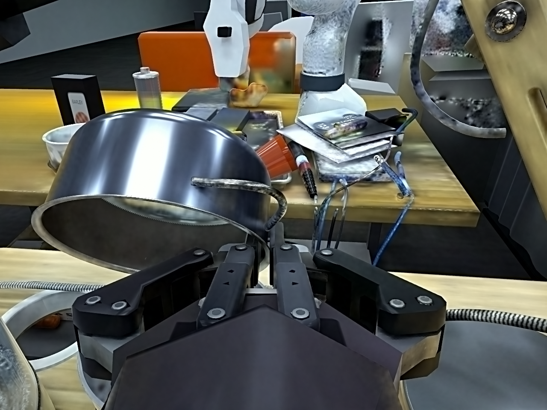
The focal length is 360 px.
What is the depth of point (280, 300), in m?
0.12
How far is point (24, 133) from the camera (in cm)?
98.6
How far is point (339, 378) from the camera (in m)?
0.07
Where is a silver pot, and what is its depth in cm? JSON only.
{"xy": [156, 180], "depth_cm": 14.8}
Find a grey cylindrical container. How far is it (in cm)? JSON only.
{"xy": [150, 86], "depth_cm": 98.0}
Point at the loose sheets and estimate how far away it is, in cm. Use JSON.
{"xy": [335, 150], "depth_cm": 75.6}
